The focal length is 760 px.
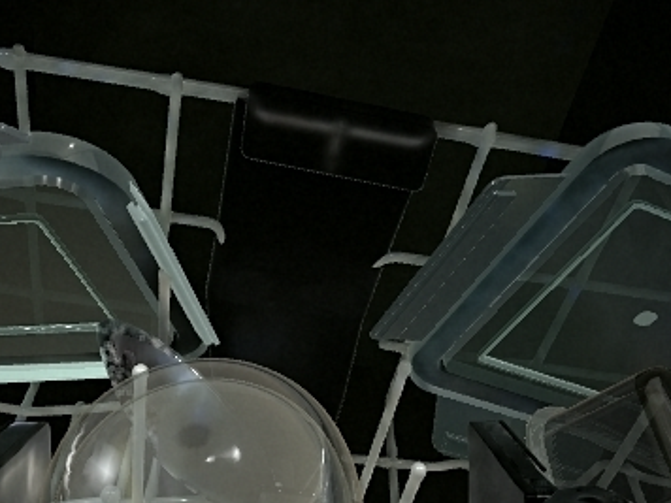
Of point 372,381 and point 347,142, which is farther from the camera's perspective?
point 372,381

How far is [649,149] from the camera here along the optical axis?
0.804 feet

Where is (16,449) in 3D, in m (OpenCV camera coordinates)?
(-0.058, 0.036, 0.134)

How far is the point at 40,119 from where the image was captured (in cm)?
82.4

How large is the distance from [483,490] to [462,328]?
0.163 m

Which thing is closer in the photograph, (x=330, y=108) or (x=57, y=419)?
(x=330, y=108)

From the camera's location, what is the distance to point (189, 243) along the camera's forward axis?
927 mm

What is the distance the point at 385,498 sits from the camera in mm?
882

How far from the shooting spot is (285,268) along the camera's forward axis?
0.316 metres

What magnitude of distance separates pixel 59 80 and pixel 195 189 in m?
0.192

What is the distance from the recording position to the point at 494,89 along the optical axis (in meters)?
0.813

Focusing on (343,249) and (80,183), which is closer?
(80,183)

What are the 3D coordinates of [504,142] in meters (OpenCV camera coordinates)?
(0.061, -0.040, 0.281)

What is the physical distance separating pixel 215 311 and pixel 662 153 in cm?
18.3

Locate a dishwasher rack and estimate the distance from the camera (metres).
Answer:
[304,228], 0.304 metres

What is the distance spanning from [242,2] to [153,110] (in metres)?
0.157

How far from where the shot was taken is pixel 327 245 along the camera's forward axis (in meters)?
0.309

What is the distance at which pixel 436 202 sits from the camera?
895 millimetres
